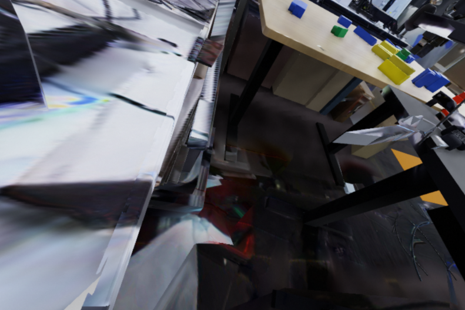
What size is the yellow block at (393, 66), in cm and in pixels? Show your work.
True size ≈ 10.0 cm
Endpoints: (385, 59), (407, 79)
Size in the image = √((407 − 385)² + (79 − 59)²) = 30 px
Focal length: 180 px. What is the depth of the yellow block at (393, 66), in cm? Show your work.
Depth = focal length × true size / size in the image = 180 × 10.0 / 30 = 60.0 cm
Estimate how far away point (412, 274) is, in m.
1.143
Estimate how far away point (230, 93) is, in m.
1.530
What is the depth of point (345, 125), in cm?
197.5
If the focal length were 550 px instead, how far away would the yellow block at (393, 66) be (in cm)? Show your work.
Depth = focal length × true size / size in the image = 550 × 10.0 / 30 = 183.3 cm
